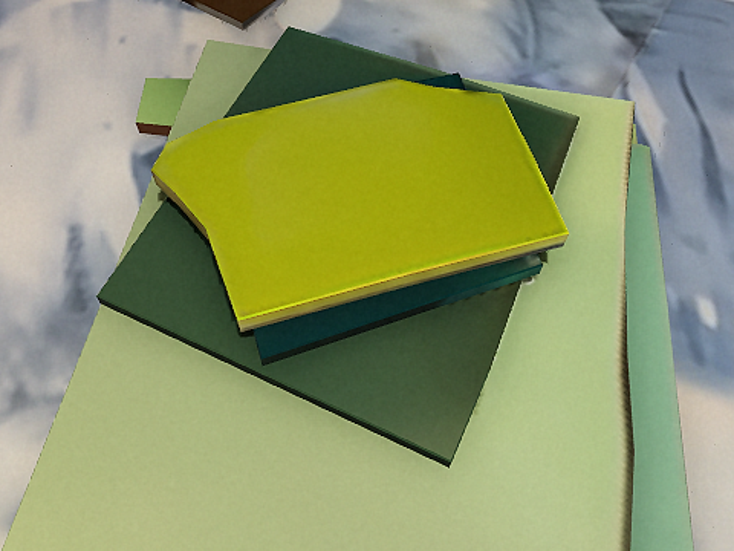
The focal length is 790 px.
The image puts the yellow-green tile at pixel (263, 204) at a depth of 0.142 m.
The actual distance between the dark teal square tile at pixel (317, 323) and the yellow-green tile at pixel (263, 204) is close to 0.024 m.
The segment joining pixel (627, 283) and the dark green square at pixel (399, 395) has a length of 0.058 m.
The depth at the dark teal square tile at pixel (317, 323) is 0.137 m.
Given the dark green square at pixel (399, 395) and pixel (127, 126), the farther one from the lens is pixel (127, 126).
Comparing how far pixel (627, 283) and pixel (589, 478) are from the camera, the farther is pixel (627, 283).
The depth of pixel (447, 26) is 0.211 m.
